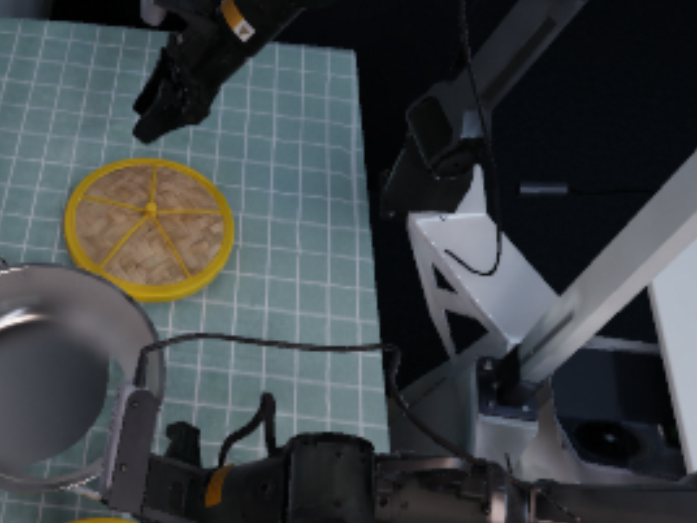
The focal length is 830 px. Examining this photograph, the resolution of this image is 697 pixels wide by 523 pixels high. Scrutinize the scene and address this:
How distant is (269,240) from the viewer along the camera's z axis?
1.10 meters

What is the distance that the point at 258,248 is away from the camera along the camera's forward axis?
1094 millimetres

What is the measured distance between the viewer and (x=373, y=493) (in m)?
0.48

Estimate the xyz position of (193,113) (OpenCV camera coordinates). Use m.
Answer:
(-0.152, -0.139, 0.787)

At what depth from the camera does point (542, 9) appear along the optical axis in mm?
938

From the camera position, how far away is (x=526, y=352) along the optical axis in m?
0.98

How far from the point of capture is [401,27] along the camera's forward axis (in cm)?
177.3

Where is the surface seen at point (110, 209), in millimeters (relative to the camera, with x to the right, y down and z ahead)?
(-309, -67, 1030)

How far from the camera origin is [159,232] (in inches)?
40.33

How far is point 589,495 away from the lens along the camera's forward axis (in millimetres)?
506

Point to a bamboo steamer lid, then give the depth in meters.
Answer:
(149,222), 1.026 meters

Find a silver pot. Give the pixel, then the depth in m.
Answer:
(24,373), 0.901 m
